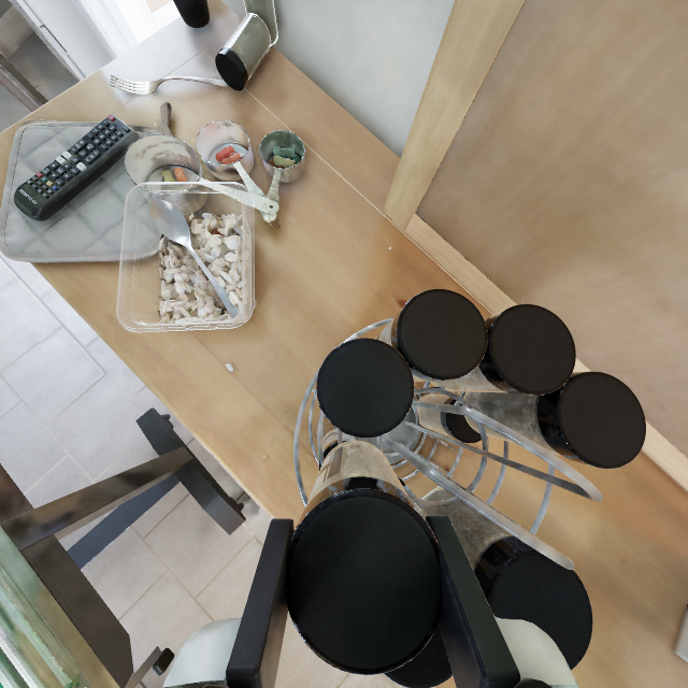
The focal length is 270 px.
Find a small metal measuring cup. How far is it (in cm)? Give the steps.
Position in the image: (283, 137)
Edges: (265, 169), (305, 162)
Apparent span = √((305 − 265)² + (169 − 162)²) = 41 px
Physical span ≈ 5.7 cm
Distance = focal length × physical span / apparent span = 270 × 5.7 / 41 = 37.5 cm
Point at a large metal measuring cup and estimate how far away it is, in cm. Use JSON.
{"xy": [154, 148], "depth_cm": 35.1}
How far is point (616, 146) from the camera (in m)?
0.184
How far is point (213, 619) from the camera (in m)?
1.046
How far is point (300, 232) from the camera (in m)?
0.384
